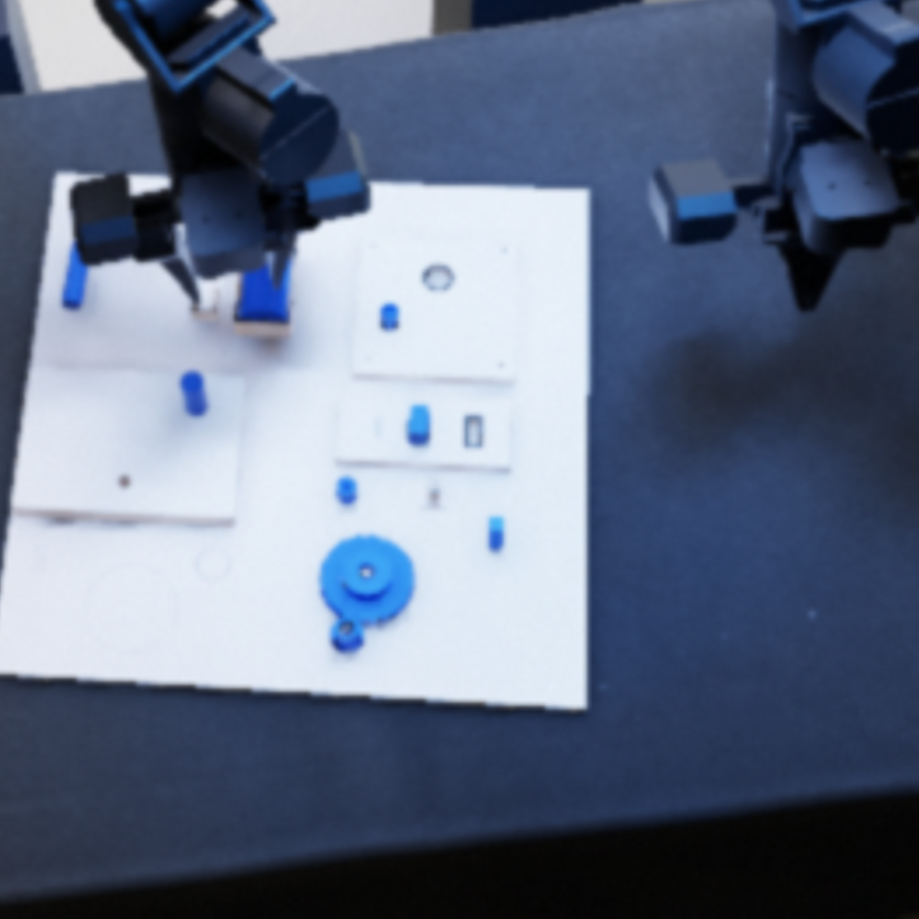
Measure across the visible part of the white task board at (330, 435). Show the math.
True size ≈ 38.1 cm
Opposite edges: (21, 419), (586, 450)
Size in the image = √((586 − 21)² + (450 − 419)²) = 566 px
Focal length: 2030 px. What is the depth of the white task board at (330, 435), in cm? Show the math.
Depth = focal length × true size ÷ size in the image = 2030 × 38.1 ÷ 566 = 136.6 cm
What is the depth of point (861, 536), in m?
1.317
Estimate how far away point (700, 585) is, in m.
1.312
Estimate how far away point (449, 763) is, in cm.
127.0
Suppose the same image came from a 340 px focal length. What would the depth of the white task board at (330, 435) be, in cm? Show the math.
Depth = focal length × true size ÷ size in the image = 340 × 38.1 ÷ 566 = 22.9 cm
